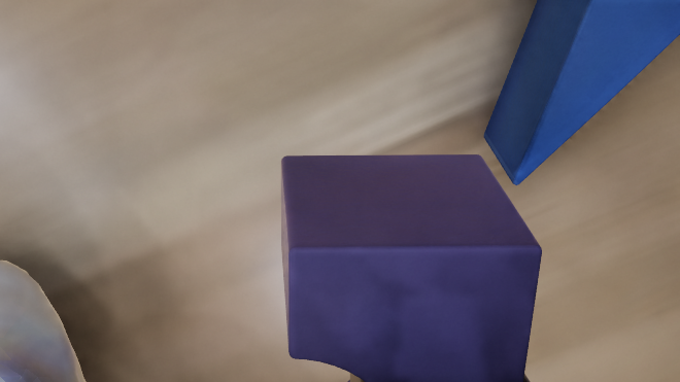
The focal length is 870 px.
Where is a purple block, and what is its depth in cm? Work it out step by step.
Location: (360, 278)
Edge pixels: (285, 299), (535, 299)
Span in the image = 535 - 285 = 250 px
Real span ≈ 3.7 cm
Distance = focal length × real span / span in the image = 870 × 3.7 / 250 = 12.9 cm
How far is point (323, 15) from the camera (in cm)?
26.1
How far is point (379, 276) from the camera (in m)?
0.126
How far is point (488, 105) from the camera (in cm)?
27.6
